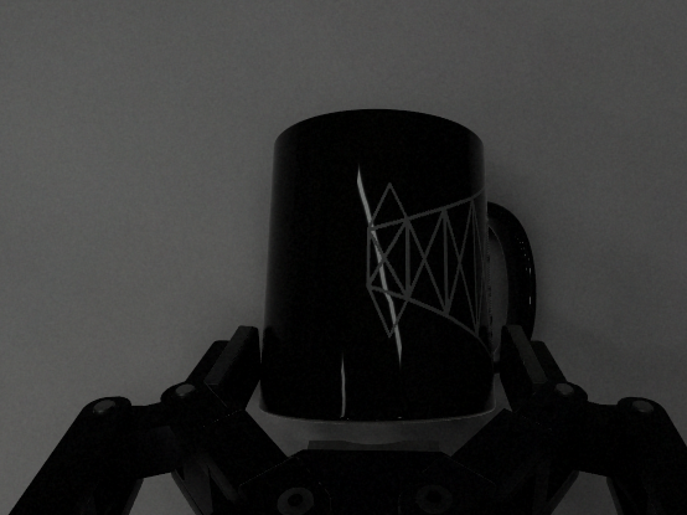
### Tell me which way, left or right, the TCP should go for the point at (680, 102).
Right.

### How far is it, along the gripper's heading, from the fingertips to the point at (680, 102)?
115 millimeters.

